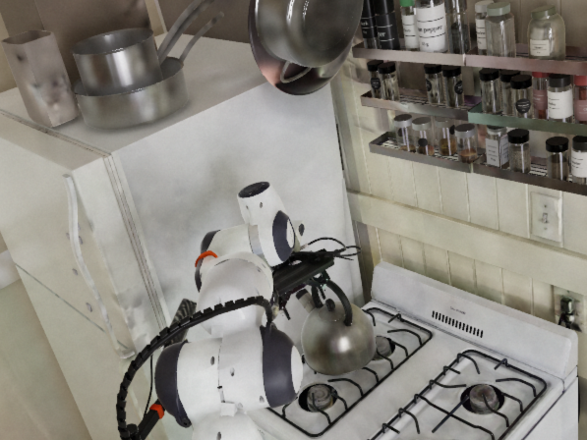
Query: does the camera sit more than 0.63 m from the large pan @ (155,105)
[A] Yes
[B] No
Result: [A]
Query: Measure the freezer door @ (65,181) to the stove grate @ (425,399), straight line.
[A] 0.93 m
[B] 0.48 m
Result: [A]
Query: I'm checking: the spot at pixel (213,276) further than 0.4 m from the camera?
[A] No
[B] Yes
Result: [B]
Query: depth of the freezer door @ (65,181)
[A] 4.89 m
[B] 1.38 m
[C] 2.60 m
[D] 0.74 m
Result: [B]
